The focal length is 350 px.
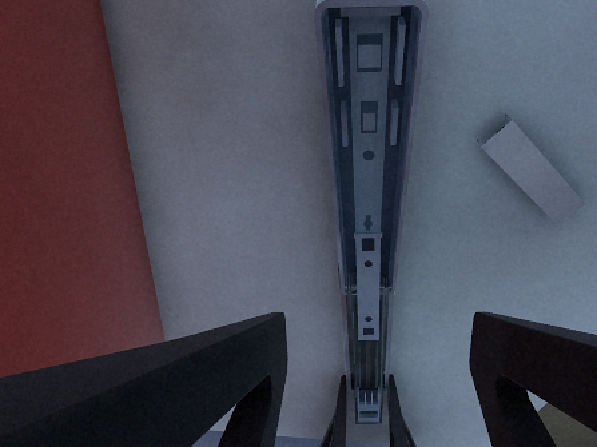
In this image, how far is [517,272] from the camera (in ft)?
0.504

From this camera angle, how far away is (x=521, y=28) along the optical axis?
0.325 feet

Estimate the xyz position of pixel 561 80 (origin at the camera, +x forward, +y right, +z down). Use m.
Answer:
(0.105, 0.088, -0.047)

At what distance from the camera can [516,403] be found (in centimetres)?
5.6

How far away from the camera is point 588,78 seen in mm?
103

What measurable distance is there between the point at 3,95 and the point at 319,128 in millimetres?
82

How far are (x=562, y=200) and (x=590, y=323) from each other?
0.322 feet

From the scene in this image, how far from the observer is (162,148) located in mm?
143

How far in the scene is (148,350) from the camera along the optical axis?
0.041m

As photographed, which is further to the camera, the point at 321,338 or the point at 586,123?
the point at 321,338

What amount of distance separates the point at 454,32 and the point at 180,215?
125 millimetres

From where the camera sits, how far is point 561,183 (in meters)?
0.118

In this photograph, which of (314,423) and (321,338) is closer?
(321,338)

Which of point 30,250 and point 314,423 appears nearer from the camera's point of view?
point 30,250

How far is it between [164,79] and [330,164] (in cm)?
6.8

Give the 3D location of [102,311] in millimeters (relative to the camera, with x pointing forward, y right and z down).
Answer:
(146, -71, 34)

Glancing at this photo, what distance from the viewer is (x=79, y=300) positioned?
0.131m
